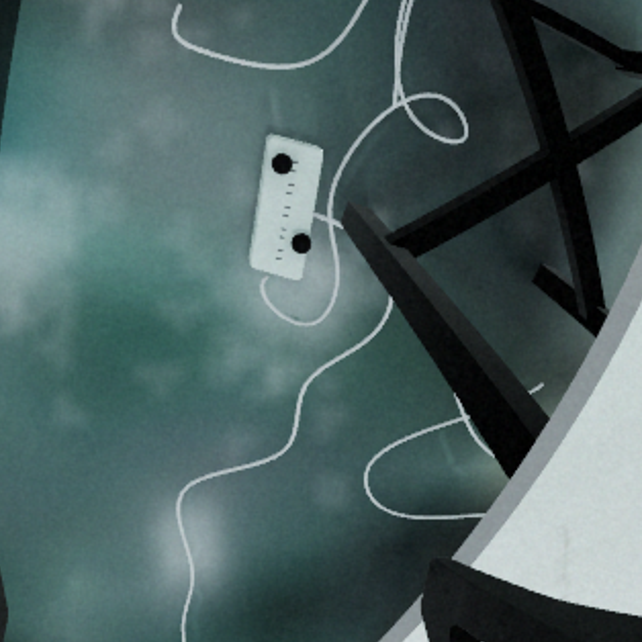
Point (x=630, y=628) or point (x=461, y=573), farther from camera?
point (x=461, y=573)
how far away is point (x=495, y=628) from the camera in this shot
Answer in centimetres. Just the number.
8.8
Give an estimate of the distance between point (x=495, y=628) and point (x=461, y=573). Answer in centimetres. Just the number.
1.6
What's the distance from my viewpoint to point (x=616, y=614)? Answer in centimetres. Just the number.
7.3
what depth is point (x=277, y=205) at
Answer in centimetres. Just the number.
92.6
